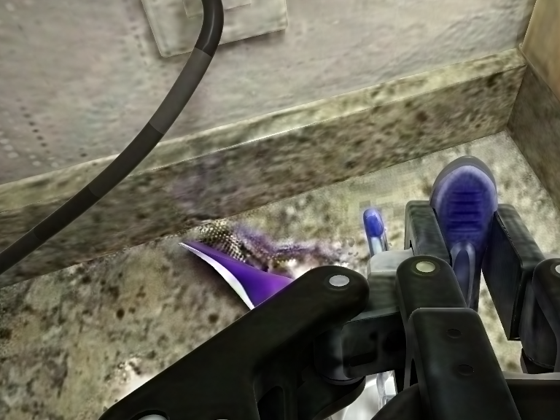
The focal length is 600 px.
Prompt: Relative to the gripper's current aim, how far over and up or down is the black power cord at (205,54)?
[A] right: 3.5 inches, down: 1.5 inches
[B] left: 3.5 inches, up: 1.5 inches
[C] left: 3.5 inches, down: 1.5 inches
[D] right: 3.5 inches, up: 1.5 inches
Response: B

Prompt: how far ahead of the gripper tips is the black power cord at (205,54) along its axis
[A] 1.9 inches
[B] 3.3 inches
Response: B

